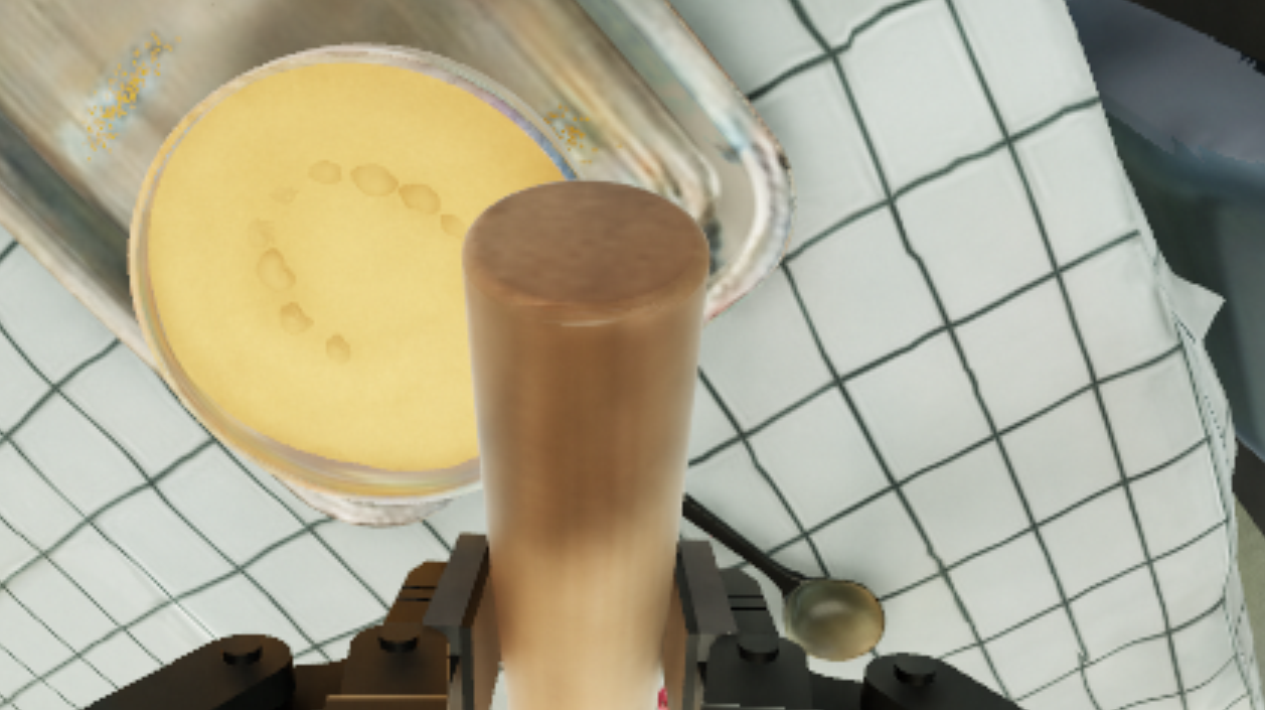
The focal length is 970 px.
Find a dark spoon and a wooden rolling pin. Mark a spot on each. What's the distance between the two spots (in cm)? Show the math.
Dark spoon: pixel (855, 614), depth ≈ 34.1 cm
Wooden rolling pin: pixel (575, 487), depth ≈ 11.1 cm
Difference across the image ≈ 11.4 cm
Depth difference = 34.1 − 11.1 = 23.0 cm
Straight-line distance = √(difference across the image² + depth difference²) = √(11.4² + 23.0²) = 25.7 cm
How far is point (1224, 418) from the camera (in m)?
0.357
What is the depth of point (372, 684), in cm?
10.3
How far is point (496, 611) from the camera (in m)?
0.145
